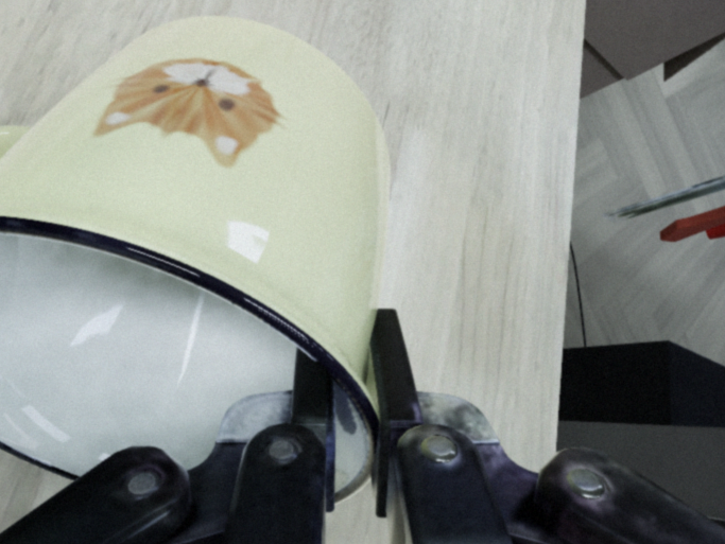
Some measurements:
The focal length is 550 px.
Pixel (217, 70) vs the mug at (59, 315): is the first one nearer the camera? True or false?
true
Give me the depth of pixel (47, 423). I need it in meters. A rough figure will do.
0.13 meters
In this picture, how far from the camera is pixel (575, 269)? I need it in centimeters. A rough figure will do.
156 centimeters
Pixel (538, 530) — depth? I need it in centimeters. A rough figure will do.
7 centimeters
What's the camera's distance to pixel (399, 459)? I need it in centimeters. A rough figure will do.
8 centimeters
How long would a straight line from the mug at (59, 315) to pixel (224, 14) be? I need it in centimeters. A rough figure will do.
15 centimeters
